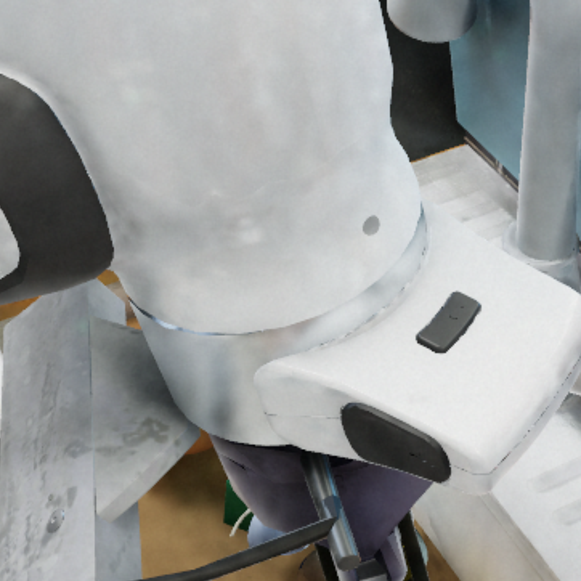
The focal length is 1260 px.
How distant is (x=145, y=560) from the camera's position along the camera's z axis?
23.51 inches

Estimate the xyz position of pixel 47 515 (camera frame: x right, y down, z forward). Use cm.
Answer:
(-6.9, 6.5, 36.5)

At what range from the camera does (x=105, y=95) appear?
11.21 inches

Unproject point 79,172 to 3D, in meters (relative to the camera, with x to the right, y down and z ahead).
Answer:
(-0.049, -0.027, 0.300)

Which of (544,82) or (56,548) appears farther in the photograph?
(544,82)

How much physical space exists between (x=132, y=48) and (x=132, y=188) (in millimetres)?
39

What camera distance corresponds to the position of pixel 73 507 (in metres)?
0.358

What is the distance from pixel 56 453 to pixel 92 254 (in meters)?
0.088

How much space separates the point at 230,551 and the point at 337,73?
0.360 meters

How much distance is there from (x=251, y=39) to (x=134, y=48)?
0.025 meters

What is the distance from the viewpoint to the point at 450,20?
1.674 feet

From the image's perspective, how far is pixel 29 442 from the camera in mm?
393

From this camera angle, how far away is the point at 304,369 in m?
0.330

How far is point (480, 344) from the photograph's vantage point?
0.333m

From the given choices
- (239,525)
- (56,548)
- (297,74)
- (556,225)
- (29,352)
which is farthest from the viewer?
(239,525)

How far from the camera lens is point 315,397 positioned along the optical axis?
334mm

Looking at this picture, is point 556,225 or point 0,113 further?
point 556,225
